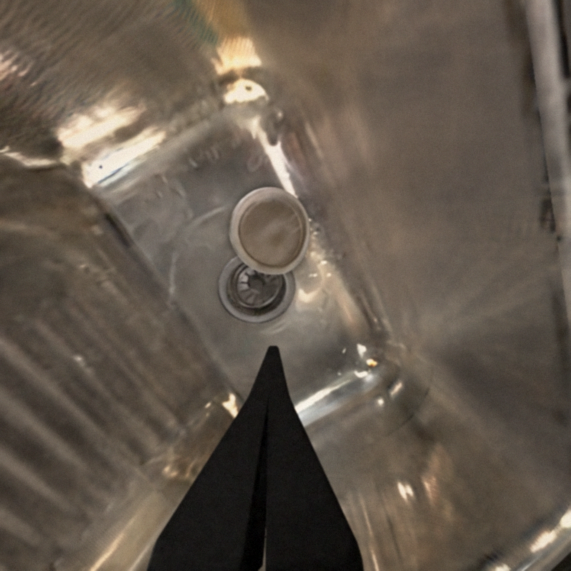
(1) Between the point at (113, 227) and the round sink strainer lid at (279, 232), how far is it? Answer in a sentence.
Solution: The distance from the round sink strainer lid at (279, 232) to the point at (113, 227) is 18.0 cm.
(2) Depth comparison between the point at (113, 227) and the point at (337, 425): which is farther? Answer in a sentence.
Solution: Checking the point at (113, 227) against the point at (337, 425), the farther from the camera turns out to be the point at (337, 425).
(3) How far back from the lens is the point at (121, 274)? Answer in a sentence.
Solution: In camera coordinates, the point at (121, 274) has a depth of 23.4 cm.
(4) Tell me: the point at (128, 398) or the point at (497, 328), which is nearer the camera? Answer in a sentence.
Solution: The point at (128, 398) and the point at (497, 328) differ in depth, and the closer of them is the point at (497, 328).
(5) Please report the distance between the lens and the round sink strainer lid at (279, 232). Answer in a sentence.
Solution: The z-distance from the camera to the round sink strainer lid at (279, 232) is 25.8 cm.
